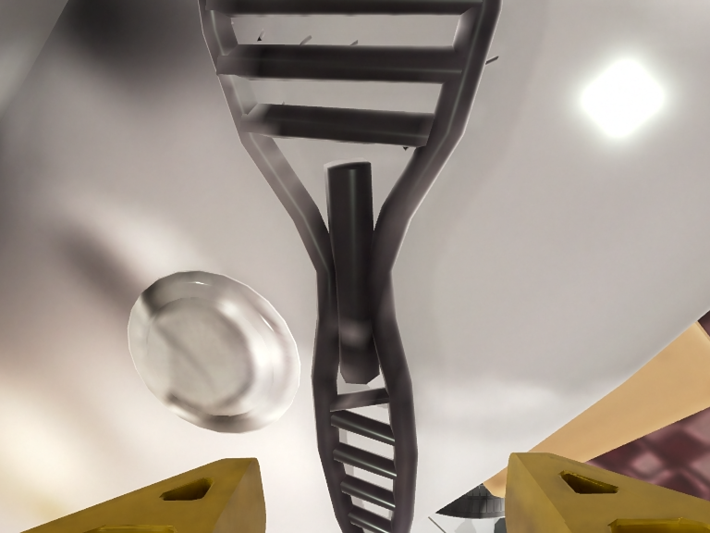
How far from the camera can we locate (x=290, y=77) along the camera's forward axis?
11.9 centimetres

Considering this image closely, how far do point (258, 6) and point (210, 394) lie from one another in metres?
0.108

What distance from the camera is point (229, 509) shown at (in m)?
0.074

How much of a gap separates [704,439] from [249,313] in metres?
0.492

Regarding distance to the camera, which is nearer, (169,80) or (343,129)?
(343,129)

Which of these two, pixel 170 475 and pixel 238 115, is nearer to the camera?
pixel 238 115

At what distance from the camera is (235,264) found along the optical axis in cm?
16.1

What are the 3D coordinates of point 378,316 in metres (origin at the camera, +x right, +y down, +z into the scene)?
(0.005, 0.011, 0.137)

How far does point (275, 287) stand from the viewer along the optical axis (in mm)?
161

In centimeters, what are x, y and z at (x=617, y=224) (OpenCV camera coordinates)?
(5.6, -0.9, 13.4)

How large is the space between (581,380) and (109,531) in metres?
0.116

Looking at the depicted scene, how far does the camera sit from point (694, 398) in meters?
0.488

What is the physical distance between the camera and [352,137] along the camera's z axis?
120 mm

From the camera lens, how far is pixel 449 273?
0.148m

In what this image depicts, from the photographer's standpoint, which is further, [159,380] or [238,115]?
[159,380]

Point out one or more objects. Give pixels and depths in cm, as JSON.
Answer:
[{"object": "clear round disc", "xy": [217, 347], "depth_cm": 16.8}]

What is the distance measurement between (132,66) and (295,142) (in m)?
0.044

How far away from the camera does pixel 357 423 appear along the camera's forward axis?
0.508 ft
